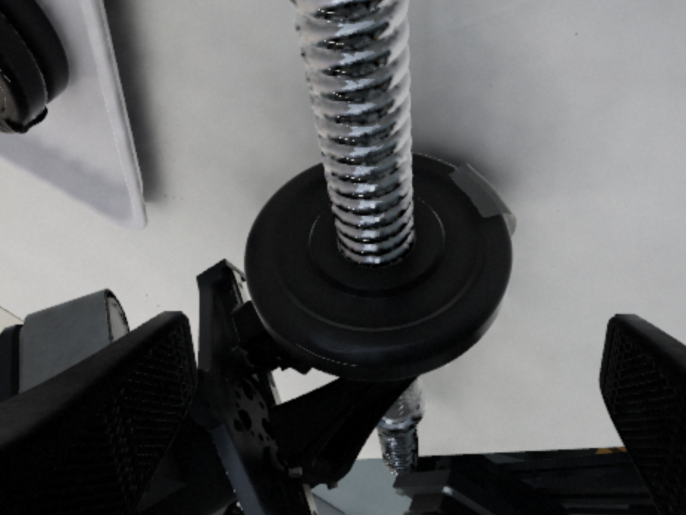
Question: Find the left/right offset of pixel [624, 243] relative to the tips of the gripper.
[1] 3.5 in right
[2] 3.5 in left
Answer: [1] 3.5 in right

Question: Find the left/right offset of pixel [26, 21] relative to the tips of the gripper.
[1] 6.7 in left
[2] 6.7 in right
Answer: [1] 6.7 in left

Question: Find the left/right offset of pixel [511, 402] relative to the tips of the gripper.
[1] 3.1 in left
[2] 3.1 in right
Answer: [2] 3.1 in right

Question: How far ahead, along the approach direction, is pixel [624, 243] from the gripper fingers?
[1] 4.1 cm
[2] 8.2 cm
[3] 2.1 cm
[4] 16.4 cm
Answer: [2] 8.2 cm

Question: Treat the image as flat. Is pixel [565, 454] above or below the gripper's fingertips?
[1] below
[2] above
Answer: [1] below

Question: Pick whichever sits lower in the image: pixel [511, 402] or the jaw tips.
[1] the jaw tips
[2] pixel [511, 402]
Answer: [2] pixel [511, 402]

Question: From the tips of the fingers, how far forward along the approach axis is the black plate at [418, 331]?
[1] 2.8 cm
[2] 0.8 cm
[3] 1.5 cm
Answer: [1] 2.8 cm

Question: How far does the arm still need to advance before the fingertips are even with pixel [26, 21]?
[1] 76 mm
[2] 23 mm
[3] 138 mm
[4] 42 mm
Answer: [3] 138 mm

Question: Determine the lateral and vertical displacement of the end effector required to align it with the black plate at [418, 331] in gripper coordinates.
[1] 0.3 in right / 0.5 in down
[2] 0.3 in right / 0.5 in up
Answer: [1] 0.3 in right / 0.5 in down

